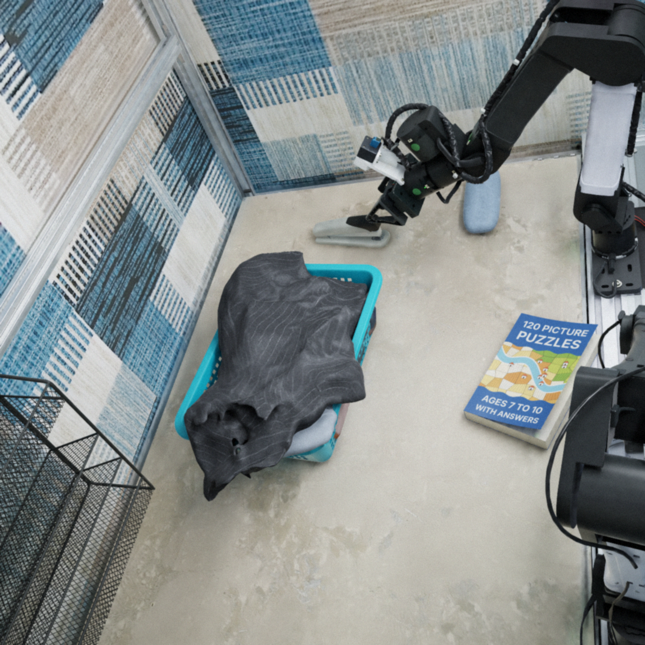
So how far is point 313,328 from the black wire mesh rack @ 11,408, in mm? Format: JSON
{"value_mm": 435}
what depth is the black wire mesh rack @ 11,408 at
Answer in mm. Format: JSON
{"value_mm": 911}
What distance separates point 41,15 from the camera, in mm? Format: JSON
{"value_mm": 1086}
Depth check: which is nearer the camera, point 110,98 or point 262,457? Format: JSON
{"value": "point 262,457"}
